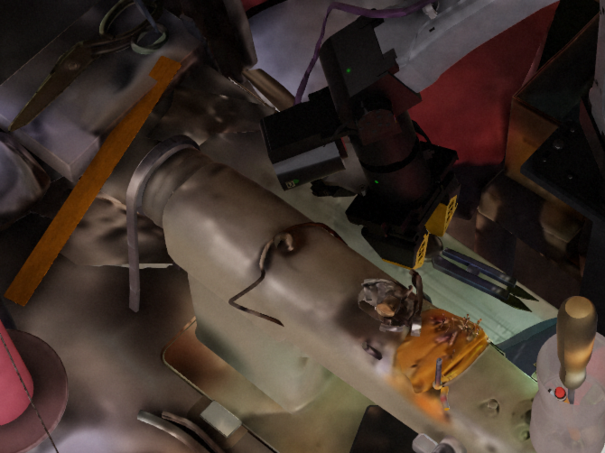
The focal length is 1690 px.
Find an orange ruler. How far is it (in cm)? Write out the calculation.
Position in the image: (16, 289)
Endpoints: (13, 301), (171, 59)
Size in the image = sqrt((171 - 13)**2 + (301 - 59)**2) = 289 px
Physical size ~ 30.6 cm
Distance from the camera = focal length * physical size / size in the image = 1690 * 30.6 / 289 = 178.9 cm
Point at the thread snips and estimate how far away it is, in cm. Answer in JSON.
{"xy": [495, 291], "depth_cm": 158.6}
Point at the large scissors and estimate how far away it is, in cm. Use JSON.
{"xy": [69, 68], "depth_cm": 176.5}
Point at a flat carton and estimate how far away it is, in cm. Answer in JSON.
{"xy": [97, 115], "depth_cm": 174.2}
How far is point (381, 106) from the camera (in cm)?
139.4
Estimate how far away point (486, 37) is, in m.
1.39
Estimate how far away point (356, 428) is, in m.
1.59
